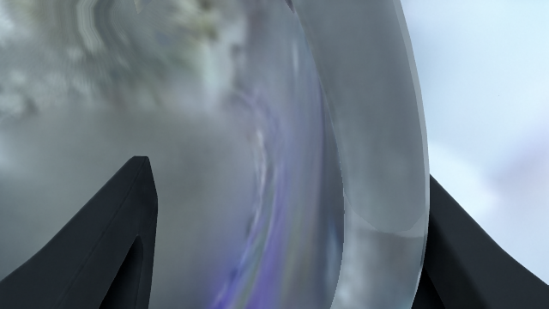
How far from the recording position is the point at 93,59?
206mm

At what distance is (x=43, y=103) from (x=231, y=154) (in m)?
0.09

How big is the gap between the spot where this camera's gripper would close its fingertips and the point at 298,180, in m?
0.04

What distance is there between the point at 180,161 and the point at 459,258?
149mm

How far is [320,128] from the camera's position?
12.8cm

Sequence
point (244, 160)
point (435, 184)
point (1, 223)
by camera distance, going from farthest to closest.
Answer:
point (1, 223)
point (244, 160)
point (435, 184)

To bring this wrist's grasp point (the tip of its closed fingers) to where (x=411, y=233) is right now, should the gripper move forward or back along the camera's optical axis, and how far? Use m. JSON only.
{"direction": "back", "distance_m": 0.032}

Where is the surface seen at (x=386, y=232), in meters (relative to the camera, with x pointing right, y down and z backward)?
(0.016, 0.011, -0.081)

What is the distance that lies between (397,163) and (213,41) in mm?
121

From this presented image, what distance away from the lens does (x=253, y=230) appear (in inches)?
6.87

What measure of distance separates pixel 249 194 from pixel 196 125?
1.42 inches

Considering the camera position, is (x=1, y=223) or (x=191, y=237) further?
(x=1, y=223)

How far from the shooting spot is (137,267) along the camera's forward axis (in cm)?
10.0

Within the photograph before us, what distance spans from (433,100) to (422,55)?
0.052ft

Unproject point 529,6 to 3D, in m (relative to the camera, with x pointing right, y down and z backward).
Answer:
(0.080, -0.046, -0.175)

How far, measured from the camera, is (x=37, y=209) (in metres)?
0.23

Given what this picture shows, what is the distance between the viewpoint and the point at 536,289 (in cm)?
6.8

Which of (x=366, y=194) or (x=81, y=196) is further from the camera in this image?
(x=81, y=196)

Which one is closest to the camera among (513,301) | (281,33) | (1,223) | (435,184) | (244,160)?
(513,301)

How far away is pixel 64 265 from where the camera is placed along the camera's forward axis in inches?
2.86

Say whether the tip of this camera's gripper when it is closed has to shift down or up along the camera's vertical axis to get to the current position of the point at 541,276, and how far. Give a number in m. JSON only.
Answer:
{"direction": "down", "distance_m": 0.038}

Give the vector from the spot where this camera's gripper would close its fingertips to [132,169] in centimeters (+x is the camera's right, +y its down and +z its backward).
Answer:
(-2.5, -0.2, 1.2)

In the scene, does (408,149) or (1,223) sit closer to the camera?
(408,149)

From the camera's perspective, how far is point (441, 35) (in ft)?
0.61

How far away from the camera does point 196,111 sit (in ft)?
0.66

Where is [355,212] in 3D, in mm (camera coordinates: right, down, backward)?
(12, 8, -82)
